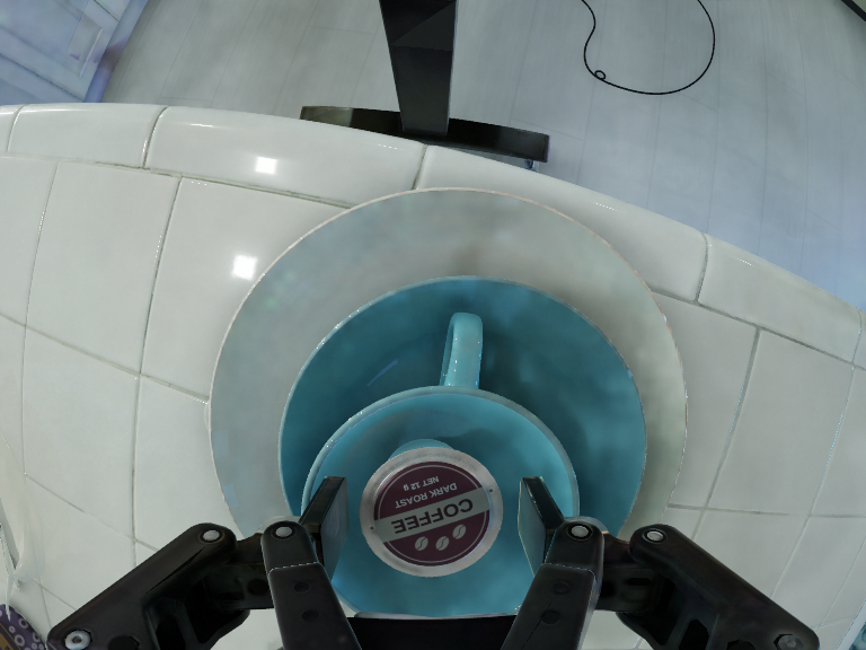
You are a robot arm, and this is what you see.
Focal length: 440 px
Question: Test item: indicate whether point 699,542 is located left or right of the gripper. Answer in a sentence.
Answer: Relative to the end effector, point 699,542 falls on the right.

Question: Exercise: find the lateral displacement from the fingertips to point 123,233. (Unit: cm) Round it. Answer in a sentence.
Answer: Compared with the fingertips, point 123,233 sits off to the side by 17 centimetres to the left.

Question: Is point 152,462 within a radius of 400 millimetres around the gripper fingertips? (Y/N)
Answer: Y

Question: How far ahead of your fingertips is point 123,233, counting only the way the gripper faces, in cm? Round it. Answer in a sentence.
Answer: The forward offset of point 123,233 from the gripper's fingertips along the gripper's axis is 6 centimetres.

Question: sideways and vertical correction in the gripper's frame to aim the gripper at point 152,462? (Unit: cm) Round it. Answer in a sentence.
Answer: The sideways and vertical offset from the gripper's axis to point 152,462 is 16 centimetres to the left and 2 centimetres down.

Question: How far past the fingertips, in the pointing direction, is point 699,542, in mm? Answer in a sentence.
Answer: Counting only the direction the gripper points, point 699,542 is ahead of the jaw tips by 61 millimetres.

